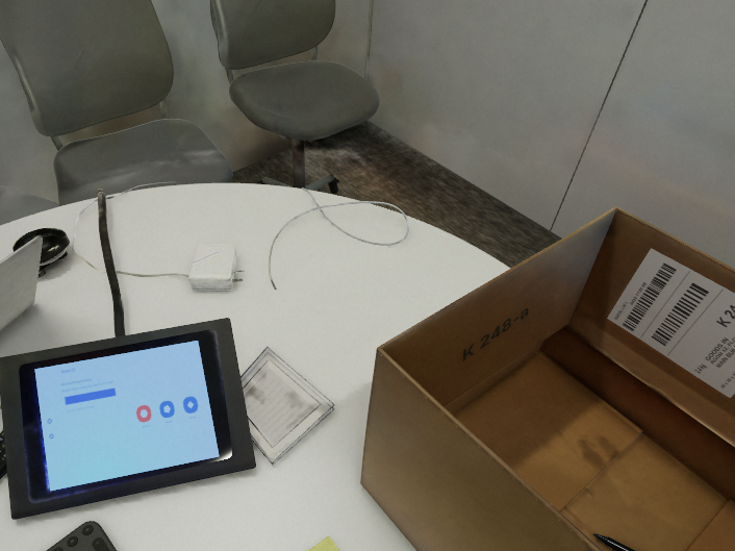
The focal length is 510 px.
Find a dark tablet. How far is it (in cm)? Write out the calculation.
Position in the image: (53, 423)
Endpoints: (4, 439), (243, 396)
Size in the image = √((243 − 4)² + (439 − 396)²) = 243 px
Real size ≈ 29.6 cm
Distance = focal length × real size / size in the image = 510 × 29.6 / 243 = 62.1 cm
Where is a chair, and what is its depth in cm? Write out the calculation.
Position in the image: (77, 42)
Endpoints: (30, 111), (171, 59)
Size in the image = √((171 − 30)² + (111 − 59)²) = 150 px
Real size ≈ 46.3 cm
Distance = focal length × real size / size in the image = 510 × 46.3 / 150 = 157.4 cm
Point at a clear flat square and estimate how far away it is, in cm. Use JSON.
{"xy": [294, 415], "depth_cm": 70.0}
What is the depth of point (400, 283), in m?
0.89
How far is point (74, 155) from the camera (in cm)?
151.7
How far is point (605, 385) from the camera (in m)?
0.70
